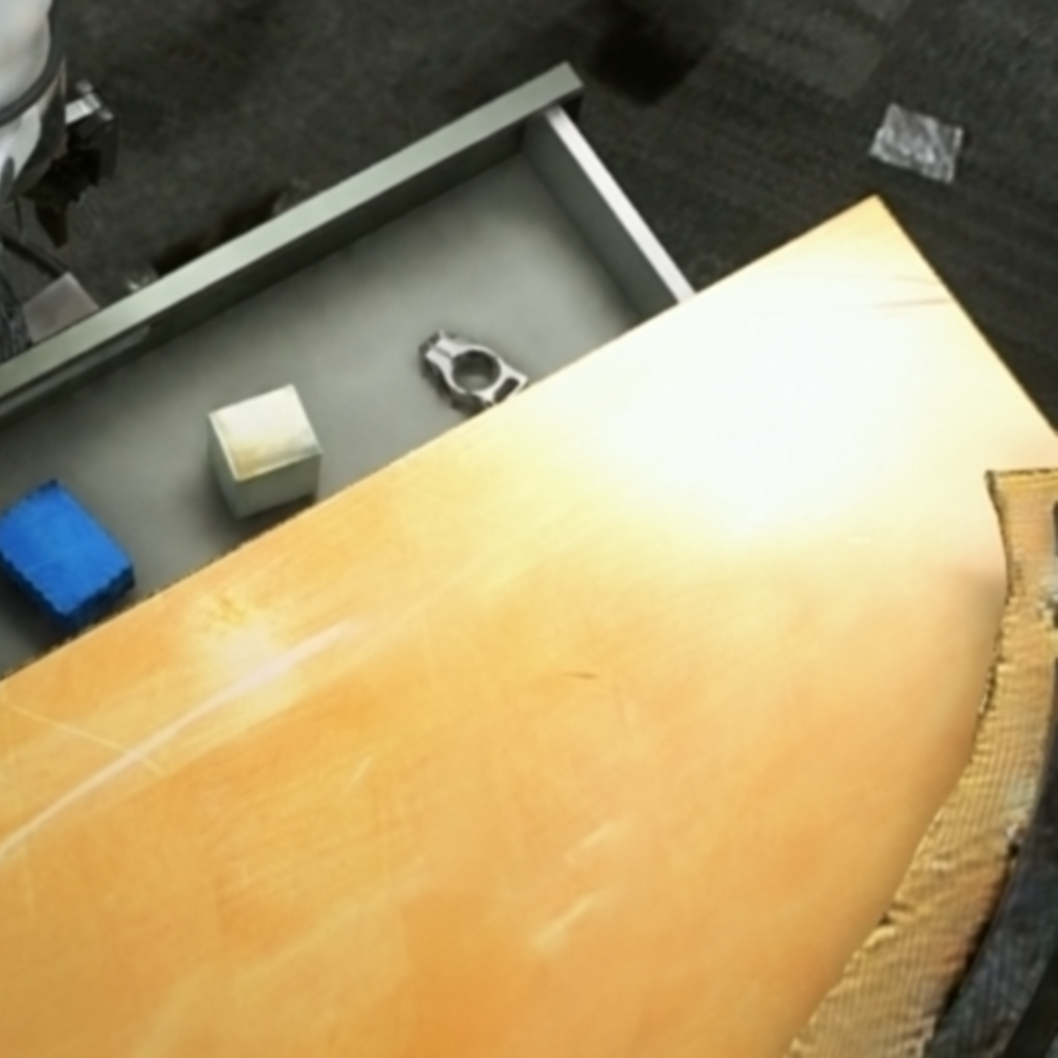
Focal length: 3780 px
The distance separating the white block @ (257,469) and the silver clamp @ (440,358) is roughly thirteen centimetres.
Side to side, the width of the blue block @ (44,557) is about seven centimetres.
